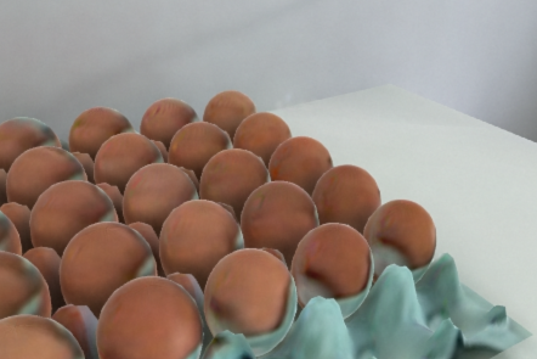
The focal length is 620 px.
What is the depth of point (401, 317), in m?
0.32
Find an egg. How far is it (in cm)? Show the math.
Pixel: (252, 290)
Edge pixels: (208, 279), (293, 318)
Size in pixels = sqrt((293 - 208)^2 + (318 - 279)^2) = 94 px
True size ≈ 4.4 cm
Depth = focal length * true size / size in pixels = 620 * 4.4 / 94 = 29.0 cm
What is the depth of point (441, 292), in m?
0.35
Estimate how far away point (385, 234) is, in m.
0.34
